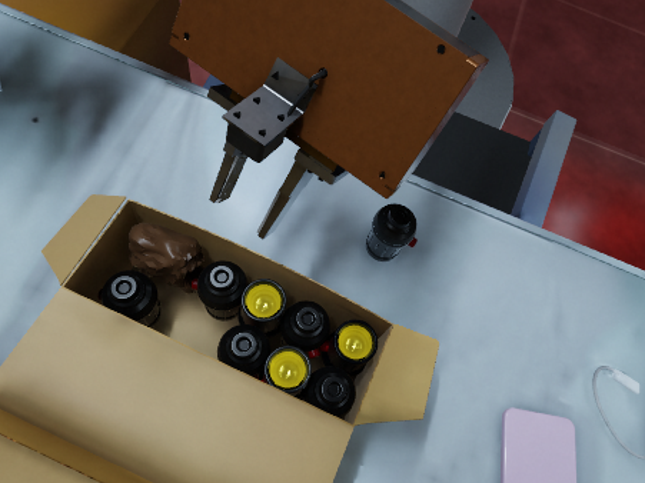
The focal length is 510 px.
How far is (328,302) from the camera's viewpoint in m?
0.398

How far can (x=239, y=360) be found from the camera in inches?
14.57

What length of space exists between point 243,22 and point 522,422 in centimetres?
38.3

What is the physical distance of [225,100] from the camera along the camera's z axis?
0.299 metres

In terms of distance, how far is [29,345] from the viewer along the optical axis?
1.086 feet

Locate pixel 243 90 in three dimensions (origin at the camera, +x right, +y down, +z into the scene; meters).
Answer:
(-0.044, -0.085, 0.289)

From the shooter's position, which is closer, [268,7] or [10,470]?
[268,7]

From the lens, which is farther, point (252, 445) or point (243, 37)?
point (252, 445)

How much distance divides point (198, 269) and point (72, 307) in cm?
10.2

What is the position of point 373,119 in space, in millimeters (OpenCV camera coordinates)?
(27, -63, 265)

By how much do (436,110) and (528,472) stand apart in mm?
328

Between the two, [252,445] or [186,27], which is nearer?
[186,27]

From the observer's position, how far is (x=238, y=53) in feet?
0.925

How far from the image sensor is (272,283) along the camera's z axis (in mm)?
391

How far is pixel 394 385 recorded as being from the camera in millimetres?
344

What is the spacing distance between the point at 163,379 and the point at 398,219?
22.2 cm

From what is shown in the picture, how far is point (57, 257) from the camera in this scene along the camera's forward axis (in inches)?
14.44
